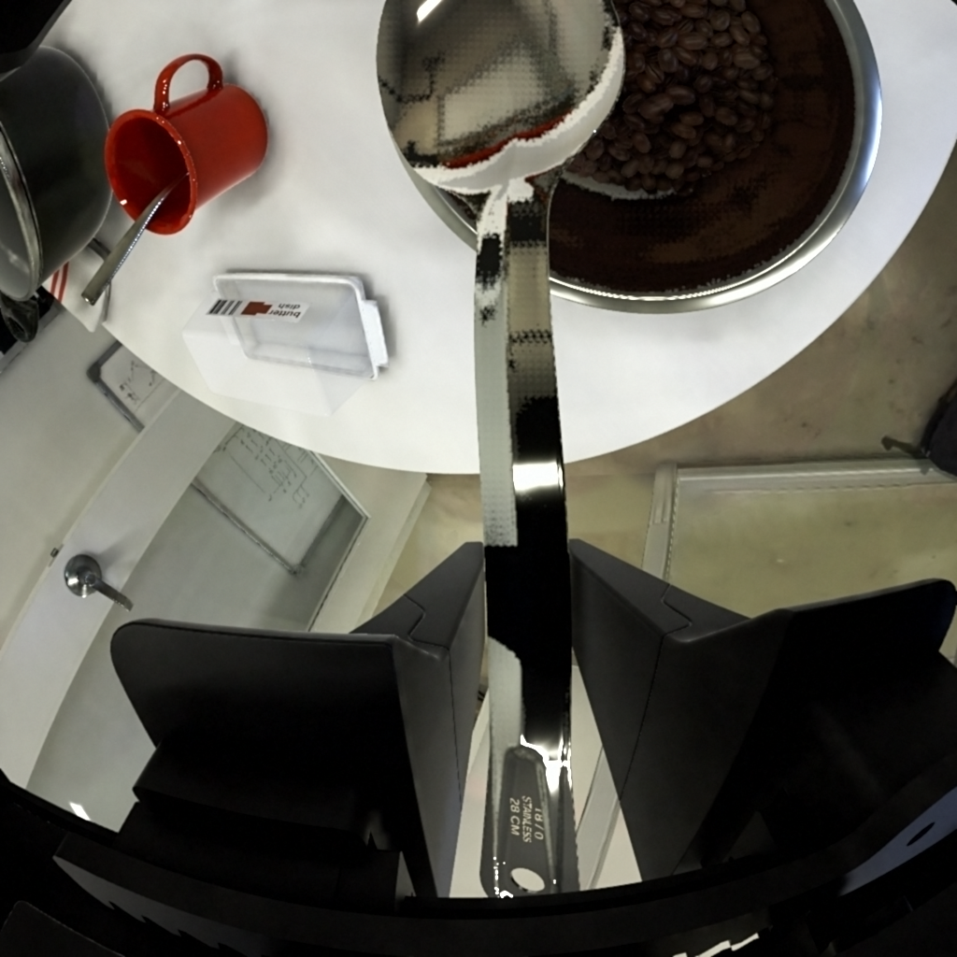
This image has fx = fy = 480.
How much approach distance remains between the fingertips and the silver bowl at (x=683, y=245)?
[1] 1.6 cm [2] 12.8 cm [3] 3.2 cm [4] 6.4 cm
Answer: [2] 12.8 cm
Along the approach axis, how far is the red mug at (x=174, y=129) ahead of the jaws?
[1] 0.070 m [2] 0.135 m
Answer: [2] 0.135 m
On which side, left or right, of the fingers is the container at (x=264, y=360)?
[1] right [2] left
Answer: [2] left
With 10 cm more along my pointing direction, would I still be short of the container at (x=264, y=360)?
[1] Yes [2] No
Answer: [1] Yes
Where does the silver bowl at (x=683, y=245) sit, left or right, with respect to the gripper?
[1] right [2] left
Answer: [1] right
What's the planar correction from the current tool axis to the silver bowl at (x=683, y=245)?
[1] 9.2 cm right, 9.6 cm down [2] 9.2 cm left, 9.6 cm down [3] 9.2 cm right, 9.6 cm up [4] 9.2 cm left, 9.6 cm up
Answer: [3] 9.2 cm right, 9.6 cm up
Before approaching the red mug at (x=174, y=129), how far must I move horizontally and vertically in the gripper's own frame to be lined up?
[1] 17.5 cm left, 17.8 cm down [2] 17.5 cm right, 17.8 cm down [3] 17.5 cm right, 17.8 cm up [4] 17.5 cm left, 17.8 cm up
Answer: [4] 17.5 cm left, 17.8 cm up
